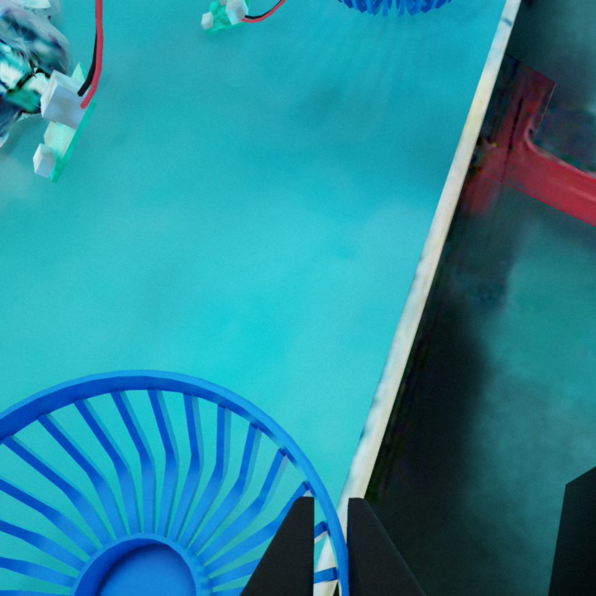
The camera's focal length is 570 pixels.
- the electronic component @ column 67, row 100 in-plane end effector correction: Left: 53mm and up: 71mm.
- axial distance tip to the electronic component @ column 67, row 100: 36mm.
